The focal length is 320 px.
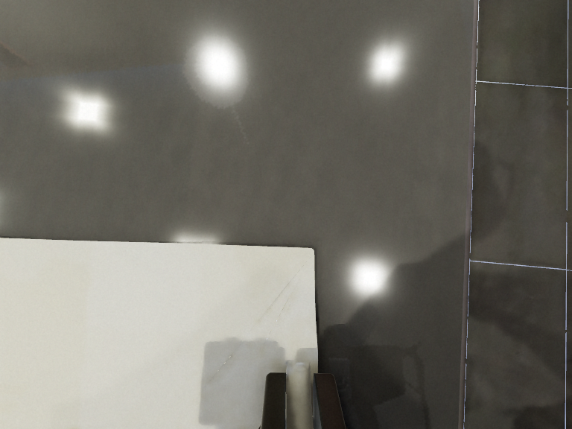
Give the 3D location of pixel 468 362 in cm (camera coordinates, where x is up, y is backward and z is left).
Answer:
(-45.9, -98.4, -56.8)

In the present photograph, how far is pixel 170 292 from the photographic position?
0.378 ft

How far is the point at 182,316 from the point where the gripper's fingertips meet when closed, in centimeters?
5.0

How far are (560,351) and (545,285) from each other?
0.663 ft

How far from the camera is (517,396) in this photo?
38.26 inches

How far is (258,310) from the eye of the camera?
0.11 m

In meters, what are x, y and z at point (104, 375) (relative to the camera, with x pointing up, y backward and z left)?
(-0.058, -0.113, 0.065)

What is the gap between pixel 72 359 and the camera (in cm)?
11.4

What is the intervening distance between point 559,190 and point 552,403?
0.66 metres

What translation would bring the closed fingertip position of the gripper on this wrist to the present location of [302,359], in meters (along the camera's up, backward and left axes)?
(0.013, -0.001, -0.001)

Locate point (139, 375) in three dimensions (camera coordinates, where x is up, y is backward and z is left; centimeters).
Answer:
(-5.7, -11.3, 5.2)

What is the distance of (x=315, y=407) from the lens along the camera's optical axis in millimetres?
98

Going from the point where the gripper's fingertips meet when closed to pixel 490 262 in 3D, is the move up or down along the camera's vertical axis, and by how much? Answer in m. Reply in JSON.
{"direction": "down", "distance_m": 0.090}

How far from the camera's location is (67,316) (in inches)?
4.57

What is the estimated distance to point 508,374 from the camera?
979 mm

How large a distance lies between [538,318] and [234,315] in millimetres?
1230

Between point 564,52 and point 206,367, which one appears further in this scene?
point 564,52

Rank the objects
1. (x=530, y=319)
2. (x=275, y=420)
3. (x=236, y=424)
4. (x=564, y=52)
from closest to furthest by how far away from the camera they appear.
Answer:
(x=275, y=420), (x=236, y=424), (x=530, y=319), (x=564, y=52)

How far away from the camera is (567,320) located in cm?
99.1

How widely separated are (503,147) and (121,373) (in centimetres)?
124.9

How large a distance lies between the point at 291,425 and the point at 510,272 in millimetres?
1162

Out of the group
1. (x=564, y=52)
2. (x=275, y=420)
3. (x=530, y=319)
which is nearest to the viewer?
(x=275, y=420)

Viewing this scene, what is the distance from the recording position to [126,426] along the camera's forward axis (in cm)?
11.2

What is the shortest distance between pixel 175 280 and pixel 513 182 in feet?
3.99

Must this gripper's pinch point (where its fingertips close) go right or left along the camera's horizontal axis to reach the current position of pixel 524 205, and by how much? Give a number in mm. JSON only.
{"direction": "right", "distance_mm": 770}

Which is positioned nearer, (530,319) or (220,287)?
(220,287)

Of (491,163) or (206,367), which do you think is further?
(491,163)
